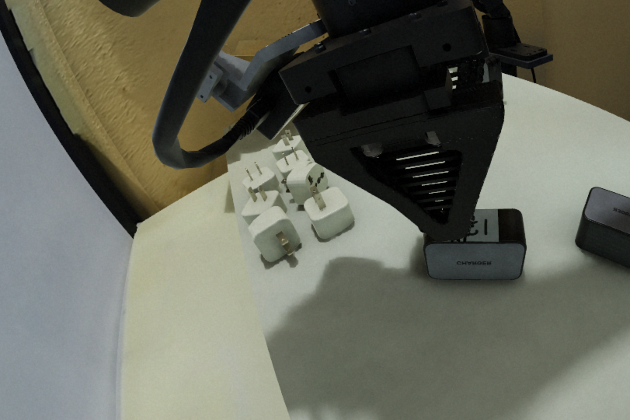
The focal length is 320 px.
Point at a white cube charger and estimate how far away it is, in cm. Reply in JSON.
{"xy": [323, 208], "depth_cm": 27.7}
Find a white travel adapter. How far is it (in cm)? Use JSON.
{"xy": [280, 232], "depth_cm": 26.9}
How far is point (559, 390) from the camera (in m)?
0.13
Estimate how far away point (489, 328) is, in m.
0.18
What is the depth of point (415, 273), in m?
0.23
